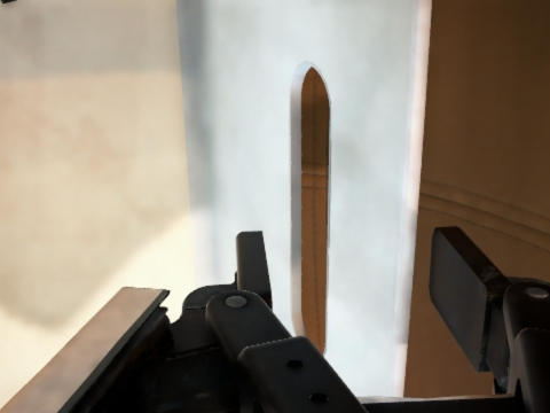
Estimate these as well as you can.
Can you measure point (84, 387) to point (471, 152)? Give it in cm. Estimated: 17.7 cm.
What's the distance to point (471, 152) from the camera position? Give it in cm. I'd estimate 22.7 cm.
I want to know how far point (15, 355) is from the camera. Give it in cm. Approximately 28.4 cm.
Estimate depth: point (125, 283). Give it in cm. Maybe 29.1 cm.
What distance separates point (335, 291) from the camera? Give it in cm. Depth: 18.5 cm.
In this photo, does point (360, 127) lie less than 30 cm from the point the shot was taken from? yes
